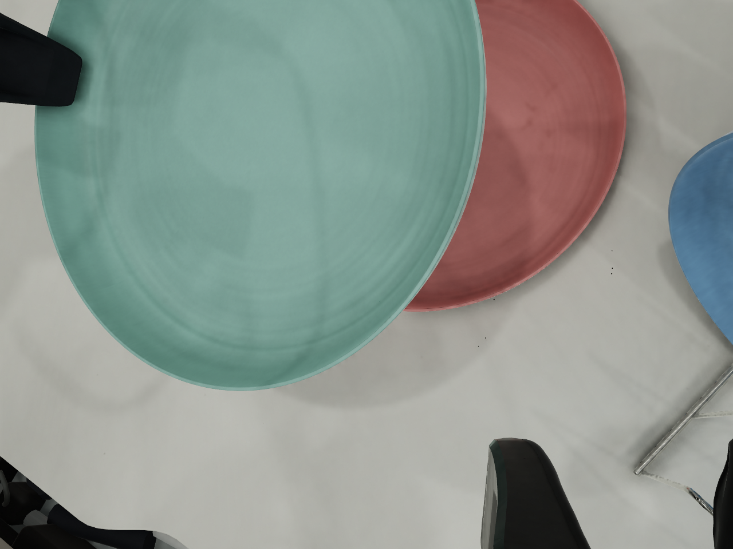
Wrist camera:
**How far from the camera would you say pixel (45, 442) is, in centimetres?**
45.1 centimetres

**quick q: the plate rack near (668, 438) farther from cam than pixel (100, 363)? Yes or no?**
No

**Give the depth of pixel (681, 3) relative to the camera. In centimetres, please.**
39.7 centimetres

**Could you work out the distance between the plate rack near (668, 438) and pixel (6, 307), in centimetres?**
40.2 centimetres

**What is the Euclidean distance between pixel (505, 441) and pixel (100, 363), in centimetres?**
39.1 centimetres

